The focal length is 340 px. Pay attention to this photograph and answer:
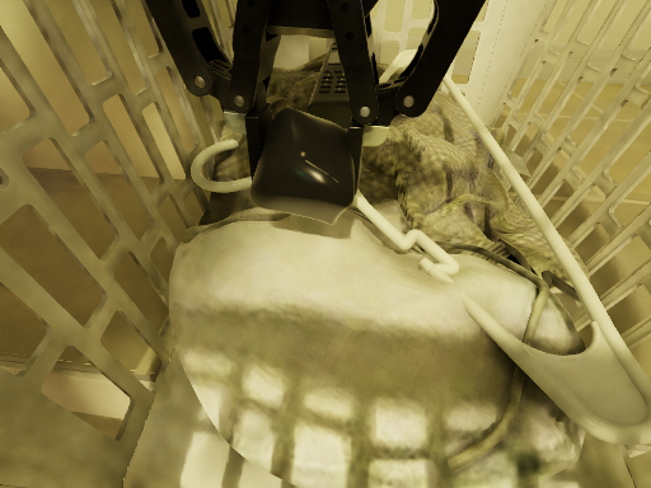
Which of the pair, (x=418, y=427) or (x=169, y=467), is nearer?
(x=418, y=427)

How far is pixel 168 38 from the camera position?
0.14 metres

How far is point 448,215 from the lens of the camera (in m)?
0.26

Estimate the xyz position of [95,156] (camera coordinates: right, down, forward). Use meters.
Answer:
(-0.288, -0.109, 0.425)

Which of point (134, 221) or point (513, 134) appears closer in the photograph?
point (134, 221)

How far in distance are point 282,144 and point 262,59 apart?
0.04 metres

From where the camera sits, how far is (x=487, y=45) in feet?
1.40

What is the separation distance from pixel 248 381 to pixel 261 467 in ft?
0.15

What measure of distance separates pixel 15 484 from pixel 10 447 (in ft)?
0.06

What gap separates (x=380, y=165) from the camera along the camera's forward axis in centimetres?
30.6

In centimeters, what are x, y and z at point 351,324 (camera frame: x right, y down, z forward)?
(1.4, 4.2, 17.7)

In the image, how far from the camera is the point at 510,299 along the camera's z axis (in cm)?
18.2

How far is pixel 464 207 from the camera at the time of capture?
25.6 cm

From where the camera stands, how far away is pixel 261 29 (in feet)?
0.43

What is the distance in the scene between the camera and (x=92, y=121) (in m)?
0.19

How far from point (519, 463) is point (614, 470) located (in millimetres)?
111

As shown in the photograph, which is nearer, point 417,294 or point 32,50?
point 417,294
